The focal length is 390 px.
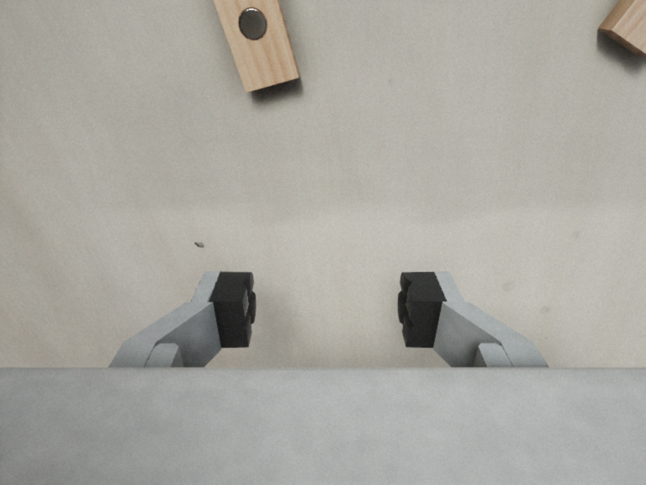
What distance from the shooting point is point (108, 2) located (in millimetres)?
117

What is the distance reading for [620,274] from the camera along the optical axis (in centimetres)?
17.3

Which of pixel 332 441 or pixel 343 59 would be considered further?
pixel 343 59

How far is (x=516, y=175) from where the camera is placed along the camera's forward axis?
0.483 ft

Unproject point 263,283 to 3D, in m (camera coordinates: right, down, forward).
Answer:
(-0.026, 0.018, 0.175)

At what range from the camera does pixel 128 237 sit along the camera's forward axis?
162 mm

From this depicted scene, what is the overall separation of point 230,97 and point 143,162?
4.2 cm

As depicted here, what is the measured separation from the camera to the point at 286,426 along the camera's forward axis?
0.218ft

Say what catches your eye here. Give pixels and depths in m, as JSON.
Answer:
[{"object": "wooden stick", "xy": [261, 63], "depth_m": 0.119}]

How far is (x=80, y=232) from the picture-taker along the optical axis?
0.161m

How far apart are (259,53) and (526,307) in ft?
0.515

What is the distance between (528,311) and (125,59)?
0.192 meters

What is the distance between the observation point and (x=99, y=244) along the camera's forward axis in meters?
0.164

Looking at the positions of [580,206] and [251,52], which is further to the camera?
[580,206]

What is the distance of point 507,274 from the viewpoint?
172 mm

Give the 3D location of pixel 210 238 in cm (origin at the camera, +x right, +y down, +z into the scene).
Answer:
(-4.6, -0.2, 16.2)

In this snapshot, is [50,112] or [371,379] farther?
[50,112]

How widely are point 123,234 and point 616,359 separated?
244 mm
